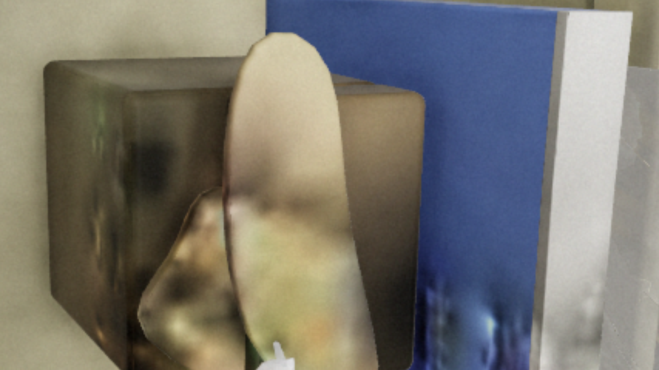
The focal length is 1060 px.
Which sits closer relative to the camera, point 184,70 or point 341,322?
point 341,322

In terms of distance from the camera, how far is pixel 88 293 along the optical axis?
1.069ft

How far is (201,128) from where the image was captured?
0.954ft

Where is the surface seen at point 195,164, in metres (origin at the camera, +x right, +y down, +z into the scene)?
(-0.037, -0.006, 0.292)

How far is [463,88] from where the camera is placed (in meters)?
0.289

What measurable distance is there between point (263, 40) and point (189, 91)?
3.7 centimetres

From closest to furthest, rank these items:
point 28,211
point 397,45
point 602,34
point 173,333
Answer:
point 602,34, point 173,333, point 397,45, point 28,211

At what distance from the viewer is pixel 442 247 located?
0.303 meters

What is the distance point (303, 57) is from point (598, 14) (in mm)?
72

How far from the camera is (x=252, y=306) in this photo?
27.2 centimetres

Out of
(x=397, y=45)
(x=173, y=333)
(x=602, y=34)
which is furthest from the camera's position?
(x=397, y=45)

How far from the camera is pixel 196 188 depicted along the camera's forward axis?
0.963 feet

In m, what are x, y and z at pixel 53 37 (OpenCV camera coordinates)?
(-0.092, -0.049, 0.355)

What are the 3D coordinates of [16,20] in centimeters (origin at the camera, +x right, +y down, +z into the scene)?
(-10.3, -5.4, 34.8)

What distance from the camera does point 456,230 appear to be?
0.297 meters

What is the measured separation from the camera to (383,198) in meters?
0.296

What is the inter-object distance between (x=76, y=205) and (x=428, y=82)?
4.56 inches

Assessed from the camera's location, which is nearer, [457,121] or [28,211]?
[457,121]

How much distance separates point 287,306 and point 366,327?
2.7 cm

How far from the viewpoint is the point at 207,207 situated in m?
0.278

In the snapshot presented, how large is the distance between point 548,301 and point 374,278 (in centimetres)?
5.4

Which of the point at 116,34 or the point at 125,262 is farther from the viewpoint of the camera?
the point at 116,34
